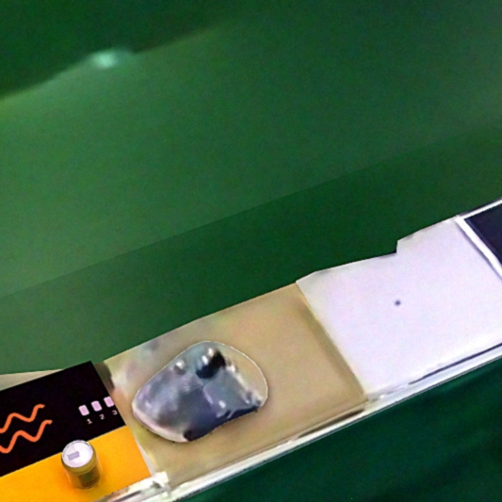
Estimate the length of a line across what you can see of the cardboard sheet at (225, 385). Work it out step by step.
Real size ≈ 47.0 cm
Opposite edges: (129, 428), (331, 339)
Apparent size = √((331 - 129)² + (428 - 339)²) = 221 px
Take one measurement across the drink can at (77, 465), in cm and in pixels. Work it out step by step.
Real size ≈ 6.5 cm
Opposite edges: (65, 471), (97, 458)
Apparent size = √((97 - 65)² + (471 - 458)²) = 35 px
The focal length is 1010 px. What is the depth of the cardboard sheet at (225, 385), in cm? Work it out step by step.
Distance from the camera = focal length · real size / apparent size = 1010 · 47.0 / 221 = 214.8 cm
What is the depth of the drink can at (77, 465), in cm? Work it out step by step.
Distance from the camera = focal length · real size / apparent size = 1010 · 6.5 / 35 = 187.6 cm
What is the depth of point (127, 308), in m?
3.19
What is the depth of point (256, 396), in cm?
207.0
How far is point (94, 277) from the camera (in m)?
3.26
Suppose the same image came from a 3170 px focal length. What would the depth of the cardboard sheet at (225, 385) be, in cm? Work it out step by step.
Distance from the camera = focal length · real size / apparent size = 3170 · 47.0 / 221 = 674.2 cm
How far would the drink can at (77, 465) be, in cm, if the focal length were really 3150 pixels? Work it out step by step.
Distance from the camera = focal length · real size / apparent size = 3150 · 6.5 / 35 = 585.0 cm
